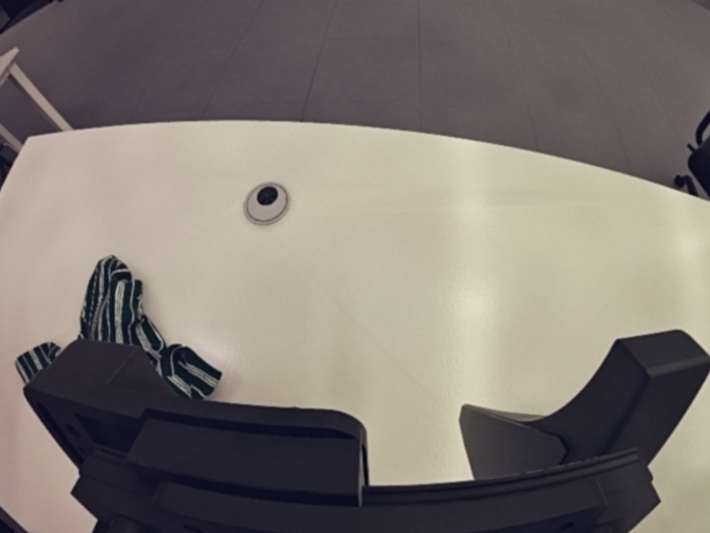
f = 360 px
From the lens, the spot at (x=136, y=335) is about 13.9 inches away.
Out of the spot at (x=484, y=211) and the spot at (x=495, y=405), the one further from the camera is the spot at (x=484, y=211).
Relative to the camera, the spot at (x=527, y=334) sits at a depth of 13.6 inches.
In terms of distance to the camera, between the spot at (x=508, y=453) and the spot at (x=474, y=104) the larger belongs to the spot at (x=474, y=104).
